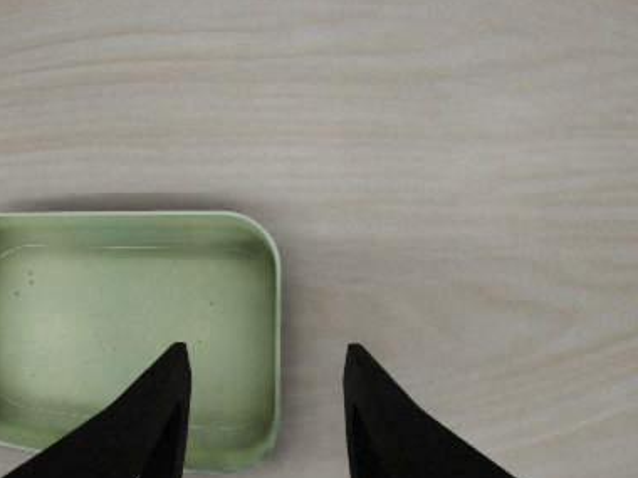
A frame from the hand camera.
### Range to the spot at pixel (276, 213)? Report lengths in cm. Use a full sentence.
From the viewpoint of this photo, the spot at pixel (276, 213) is 16.3 centimetres away.

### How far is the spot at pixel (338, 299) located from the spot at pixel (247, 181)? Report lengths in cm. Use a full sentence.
Going straight from the spot at pixel (338, 299) to the spot at pixel (247, 181) covers 5.5 centimetres.

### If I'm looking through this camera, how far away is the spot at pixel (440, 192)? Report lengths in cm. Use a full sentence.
Seen from the camera, the spot at pixel (440, 192) lies at a depth of 17.0 centimetres.

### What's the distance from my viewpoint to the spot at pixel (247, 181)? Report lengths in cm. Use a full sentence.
The photo places the spot at pixel (247, 181) at a depth of 16.3 centimetres.

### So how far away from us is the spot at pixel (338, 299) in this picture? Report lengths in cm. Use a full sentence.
The camera sees the spot at pixel (338, 299) at a depth of 16.1 centimetres.

